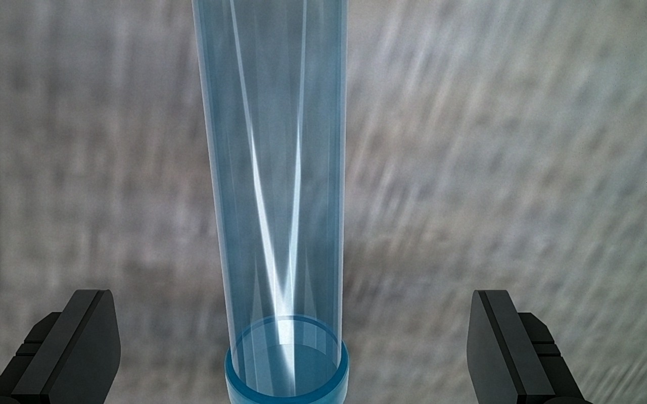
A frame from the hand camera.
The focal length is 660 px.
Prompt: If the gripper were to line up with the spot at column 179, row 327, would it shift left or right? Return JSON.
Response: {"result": "left"}

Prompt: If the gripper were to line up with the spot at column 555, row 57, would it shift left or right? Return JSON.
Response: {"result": "right"}

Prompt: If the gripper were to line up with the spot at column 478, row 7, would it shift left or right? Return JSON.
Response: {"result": "right"}

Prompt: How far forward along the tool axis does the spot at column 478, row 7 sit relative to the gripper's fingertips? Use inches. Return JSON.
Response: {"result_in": 0.6}

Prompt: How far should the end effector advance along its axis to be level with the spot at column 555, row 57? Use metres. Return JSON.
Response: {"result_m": 0.019}

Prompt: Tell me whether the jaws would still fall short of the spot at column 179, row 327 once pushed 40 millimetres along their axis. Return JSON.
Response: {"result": false}

